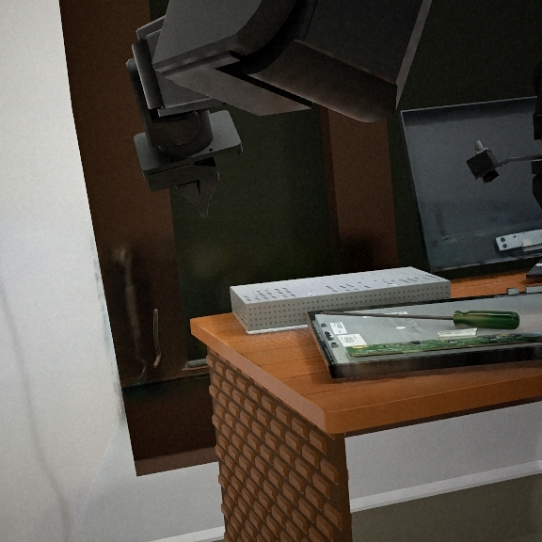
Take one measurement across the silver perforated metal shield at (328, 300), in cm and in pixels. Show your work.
True size ≈ 26.3 cm
Edges: (232, 311), (450, 287)
Size in pixels = √((450 - 232)² + (311 - 287)²) = 219 px
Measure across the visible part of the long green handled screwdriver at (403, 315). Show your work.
True size ≈ 20.8 cm
Edges: (323, 311), (520, 321)
Size in pixels = √((520 - 323)² + (321 - 311)²) = 197 px
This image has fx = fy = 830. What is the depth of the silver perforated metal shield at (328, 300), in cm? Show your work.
Distance = focal length × true size / size in pixels = 830 × 26.3 / 219 = 99.7 cm
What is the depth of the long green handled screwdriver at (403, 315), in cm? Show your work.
Distance = focal length × true size / size in pixels = 830 × 20.8 / 197 = 87.6 cm
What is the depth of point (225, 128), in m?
0.834
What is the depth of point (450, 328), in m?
0.830
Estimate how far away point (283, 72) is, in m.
0.458
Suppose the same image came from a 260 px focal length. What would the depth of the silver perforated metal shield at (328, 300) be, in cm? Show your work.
Distance = focal length × true size / size in pixels = 260 × 26.3 / 219 = 31.2 cm
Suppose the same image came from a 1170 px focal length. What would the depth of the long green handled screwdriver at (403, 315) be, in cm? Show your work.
Distance = focal length × true size / size in pixels = 1170 × 20.8 / 197 = 123.5 cm
